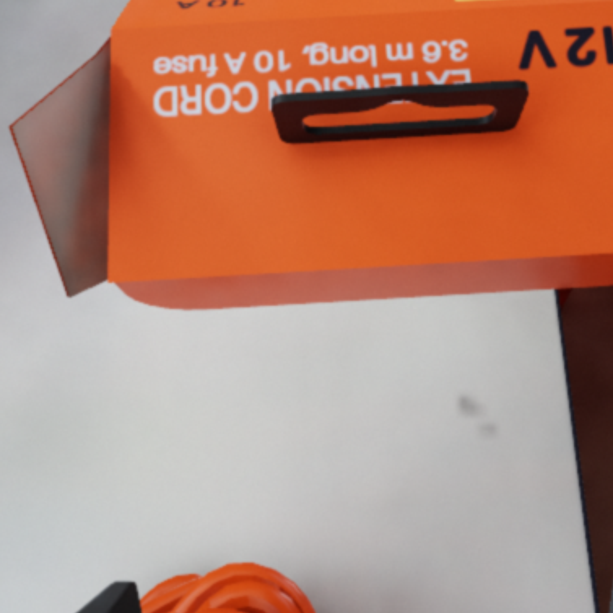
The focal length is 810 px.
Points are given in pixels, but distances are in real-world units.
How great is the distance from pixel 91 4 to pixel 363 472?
0.351 metres

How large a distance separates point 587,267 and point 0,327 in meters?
0.253

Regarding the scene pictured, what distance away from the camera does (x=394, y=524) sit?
0.259 m

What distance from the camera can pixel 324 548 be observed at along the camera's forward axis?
0.840 ft

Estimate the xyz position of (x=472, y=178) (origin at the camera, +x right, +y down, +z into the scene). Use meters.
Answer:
(0.030, -0.023, 0.141)

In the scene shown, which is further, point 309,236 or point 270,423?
point 270,423

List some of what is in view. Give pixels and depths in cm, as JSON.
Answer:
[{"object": "extension cord box", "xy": [335, 168], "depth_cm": 14.4}]

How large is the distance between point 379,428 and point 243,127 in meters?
0.159

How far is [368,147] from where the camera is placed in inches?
5.67

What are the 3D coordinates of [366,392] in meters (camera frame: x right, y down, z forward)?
(0.022, 0.031, 0.292)

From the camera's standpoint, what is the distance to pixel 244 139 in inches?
5.76

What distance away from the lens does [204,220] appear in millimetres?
144

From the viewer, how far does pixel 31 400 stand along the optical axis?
30.5 centimetres

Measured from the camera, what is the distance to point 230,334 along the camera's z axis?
0.316m

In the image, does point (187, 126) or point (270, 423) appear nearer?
point (187, 126)

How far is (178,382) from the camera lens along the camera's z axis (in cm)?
30.3

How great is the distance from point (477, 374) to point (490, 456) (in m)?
0.034

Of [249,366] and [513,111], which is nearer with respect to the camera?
[513,111]
